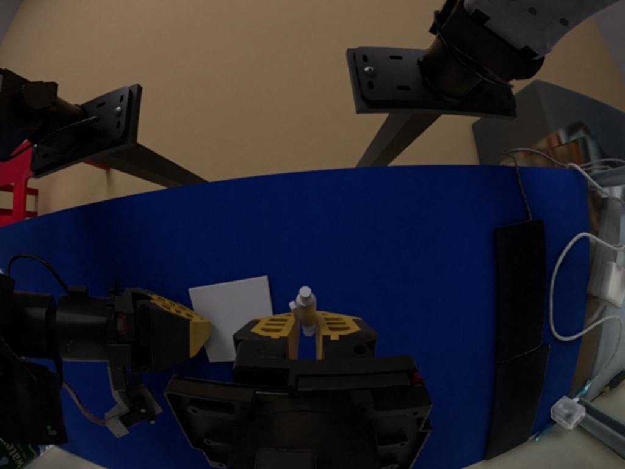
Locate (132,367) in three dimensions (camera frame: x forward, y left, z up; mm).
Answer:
(180, 151, -112)

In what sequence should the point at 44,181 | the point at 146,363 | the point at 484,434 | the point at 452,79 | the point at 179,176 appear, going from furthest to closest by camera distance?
1. the point at 44,181
2. the point at 179,176
3. the point at 484,434
4. the point at 452,79
5. the point at 146,363

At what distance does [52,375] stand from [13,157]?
0.719 feet

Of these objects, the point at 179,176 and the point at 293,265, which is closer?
the point at 293,265

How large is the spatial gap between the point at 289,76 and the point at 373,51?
3.004 feet

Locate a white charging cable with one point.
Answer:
[616,248]

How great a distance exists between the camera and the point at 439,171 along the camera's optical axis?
0.26 meters

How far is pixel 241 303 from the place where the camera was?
9.92 inches

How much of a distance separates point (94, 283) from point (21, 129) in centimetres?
19.3

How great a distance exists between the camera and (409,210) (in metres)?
0.26

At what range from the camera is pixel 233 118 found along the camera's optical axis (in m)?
1.02

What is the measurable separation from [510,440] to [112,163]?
2.395 ft

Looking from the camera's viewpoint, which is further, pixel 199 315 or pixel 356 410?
pixel 199 315

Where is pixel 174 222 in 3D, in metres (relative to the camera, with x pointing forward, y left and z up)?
(0.256, 0.139, 0.012)

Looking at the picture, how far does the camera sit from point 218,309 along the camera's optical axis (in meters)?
0.25

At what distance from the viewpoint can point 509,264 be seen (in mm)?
249

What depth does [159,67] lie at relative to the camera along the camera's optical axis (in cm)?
101.8

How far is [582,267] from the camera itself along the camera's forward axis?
260 millimetres
